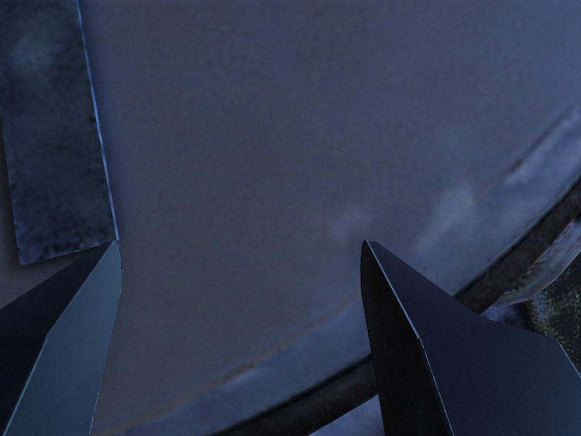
**For the narrow grey strip at pixel [68, 216] and the spot at [370, 260], whose distance to the camera is larger? Reply in plain English.**
The narrow grey strip at pixel [68, 216] is more distant.

**How far does the camera sit from the spot at [67, 186]? Reply in plain English.**
Approximately 14.8 cm.

**From where this photo was taken, how far away is the spot at [431, 174]? Reply in plain English.**
It's 15.2 cm away.

**Which object, the spot at [556, 263] or the spot at [113, 121], has more distance to the camera? Reply in plain English.**
The spot at [556, 263], by depth.

**Distance from the narrow grey strip at pixel [68, 216] to the spot at [113, 121]? Reply in plain English.**
About 2.1 cm apart.

**What's the distance to the spot at [544, 123] from the camera position? Reply in plain English.**
It's roughly 15.3 cm from the lens.

**Based on this photo, what's the distance between the spot at [370, 260] and the spot at [544, 123]? Reply in plain English.**
~7.5 cm

**The spot at [237, 303] is how far from the camera? Reply in plain English.**
About 15.1 cm from the camera.

